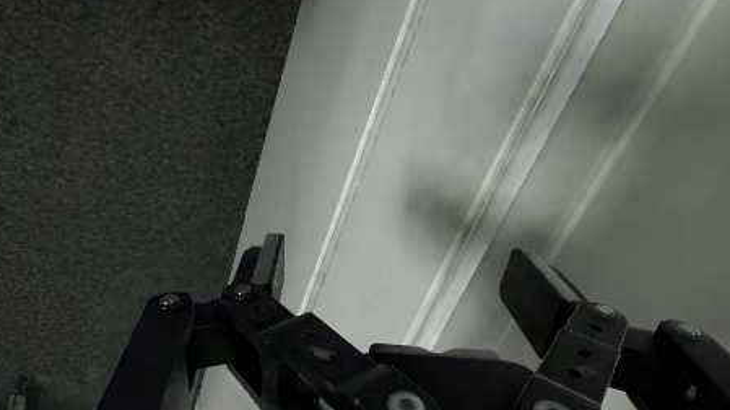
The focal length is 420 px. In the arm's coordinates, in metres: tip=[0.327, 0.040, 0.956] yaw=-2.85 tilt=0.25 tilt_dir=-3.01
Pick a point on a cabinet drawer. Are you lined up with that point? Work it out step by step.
Cabinet drawer: at (496, 18)
Spot straight below the gripper: (242, 54)
Error right in the picture ≈ 0.100 m
Error up in the picture ≈ 0.086 m
Picture right, in the arm's axes = (cos(yaw), sin(yaw)) = (cos(-2.85), sin(-2.85)) = (-0.958, -0.287)
Picture up, in the arm's axes = (-sin(yaw), cos(yaw)) = (0.287, -0.958)
Move = error right × picture right + error up × picture up = 0.100 × (-0.958, -0.287) + 0.086 × (0.287, -0.958) = (-0.071, -0.111) m
Target = tip + move = (0.327, 0.040) + (-0.071, -0.111) = (0.256, -0.071) m
Distance to move = √((-0.071)² + (-0.111)²) = 0.132 m
Lined up (within 0.02 m)? 0.132 ≥ 0.02, so no
